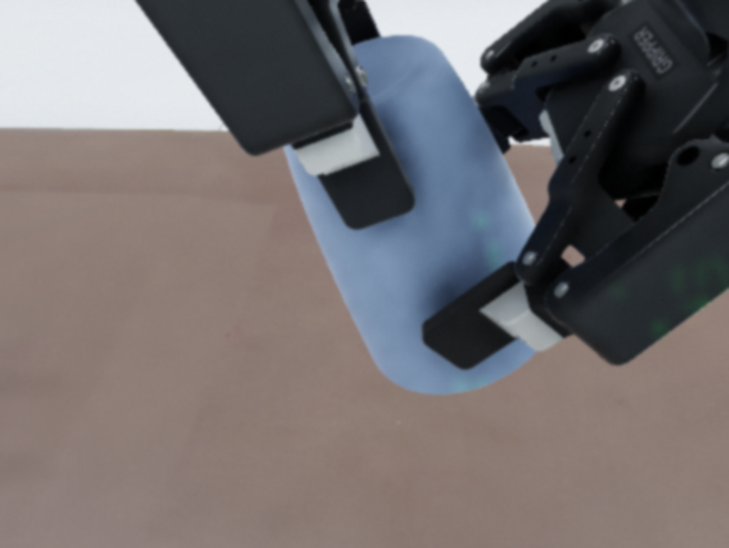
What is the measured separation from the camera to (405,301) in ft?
0.756

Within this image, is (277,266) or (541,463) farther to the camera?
(277,266)

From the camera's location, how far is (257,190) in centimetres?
78.3

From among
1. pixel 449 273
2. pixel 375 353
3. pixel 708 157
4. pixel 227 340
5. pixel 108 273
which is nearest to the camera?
pixel 708 157

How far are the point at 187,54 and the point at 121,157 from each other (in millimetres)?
735

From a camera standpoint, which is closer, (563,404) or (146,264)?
(563,404)

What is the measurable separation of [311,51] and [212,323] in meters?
0.511

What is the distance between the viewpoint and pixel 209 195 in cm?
77.1

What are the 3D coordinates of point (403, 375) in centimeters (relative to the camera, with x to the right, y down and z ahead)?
(1.5, 3.6, 25.9)

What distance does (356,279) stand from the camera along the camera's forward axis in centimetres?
23.4

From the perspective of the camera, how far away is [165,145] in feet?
2.786

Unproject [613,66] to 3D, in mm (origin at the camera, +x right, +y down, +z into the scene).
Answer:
(77, -64, 216)

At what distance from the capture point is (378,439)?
53.3 centimetres

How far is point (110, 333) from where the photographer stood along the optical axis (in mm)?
622

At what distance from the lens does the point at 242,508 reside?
0.499 metres

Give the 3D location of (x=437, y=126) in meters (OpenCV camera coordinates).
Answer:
(0.021, -0.042, 0.205)

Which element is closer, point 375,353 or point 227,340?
point 375,353

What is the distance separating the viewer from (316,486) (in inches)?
19.98

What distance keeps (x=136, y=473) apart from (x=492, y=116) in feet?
1.256

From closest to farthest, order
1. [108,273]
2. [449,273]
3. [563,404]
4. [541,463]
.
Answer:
1. [449,273]
2. [541,463]
3. [563,404]
4. [108,273]

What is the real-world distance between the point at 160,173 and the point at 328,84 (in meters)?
0.690

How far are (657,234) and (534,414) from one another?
1.316 feet

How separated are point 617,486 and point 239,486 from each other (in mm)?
262
